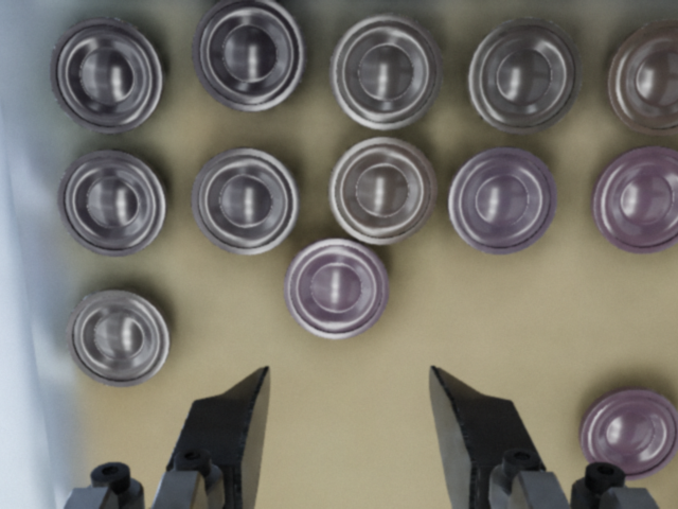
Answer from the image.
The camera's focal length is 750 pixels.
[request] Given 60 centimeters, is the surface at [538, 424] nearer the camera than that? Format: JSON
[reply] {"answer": true}
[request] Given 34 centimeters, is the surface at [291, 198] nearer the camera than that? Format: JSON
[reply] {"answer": true}
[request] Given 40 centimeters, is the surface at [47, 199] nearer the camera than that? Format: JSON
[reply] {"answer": true}
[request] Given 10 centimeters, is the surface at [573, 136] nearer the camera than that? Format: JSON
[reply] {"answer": false}
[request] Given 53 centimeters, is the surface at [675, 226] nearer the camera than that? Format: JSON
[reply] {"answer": true}
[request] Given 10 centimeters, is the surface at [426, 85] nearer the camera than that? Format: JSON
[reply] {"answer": false}
